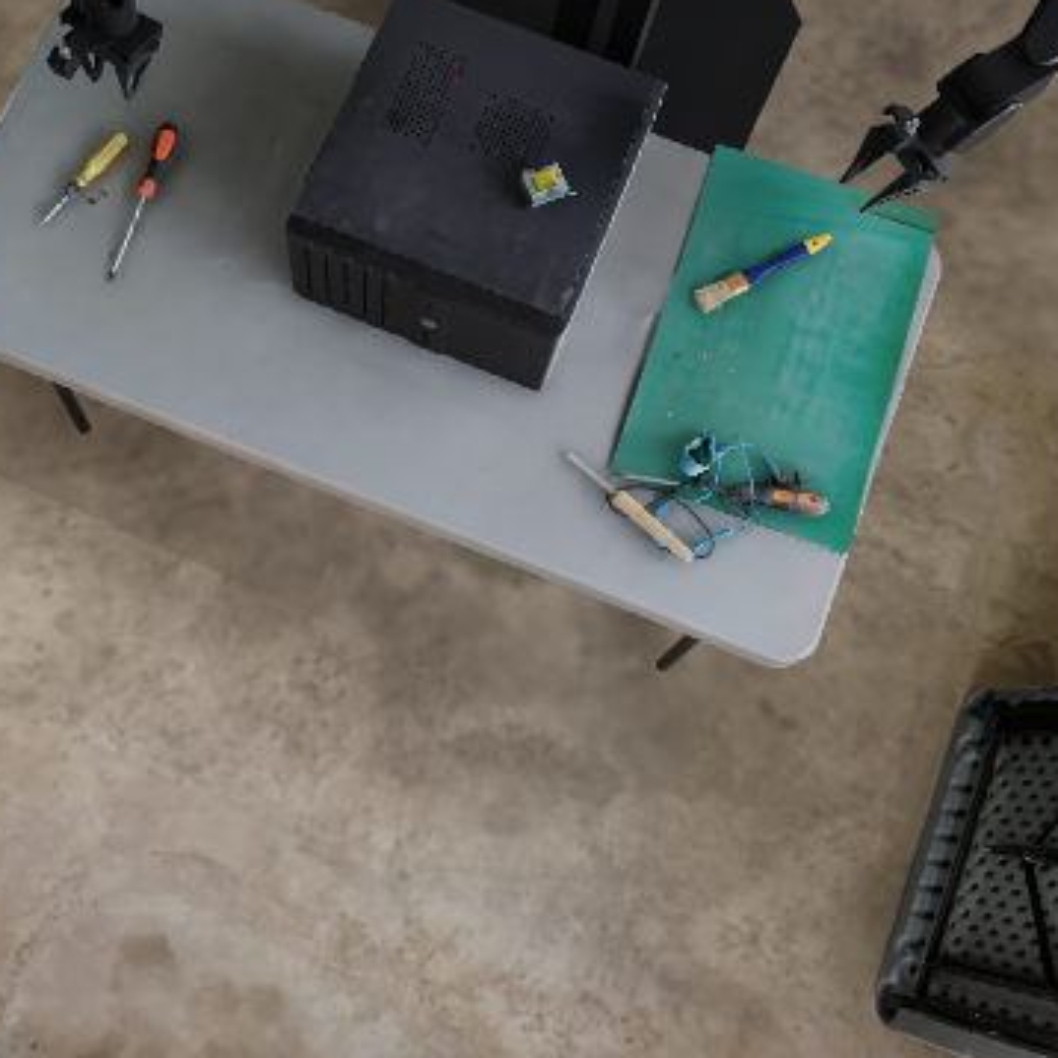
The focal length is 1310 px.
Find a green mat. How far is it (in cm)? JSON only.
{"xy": [843, 314], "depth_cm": 166.7}
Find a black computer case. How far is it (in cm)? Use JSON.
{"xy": [450, 131], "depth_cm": 153.4}
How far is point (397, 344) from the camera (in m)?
1.65
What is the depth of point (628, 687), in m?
2.28
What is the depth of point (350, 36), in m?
1.76
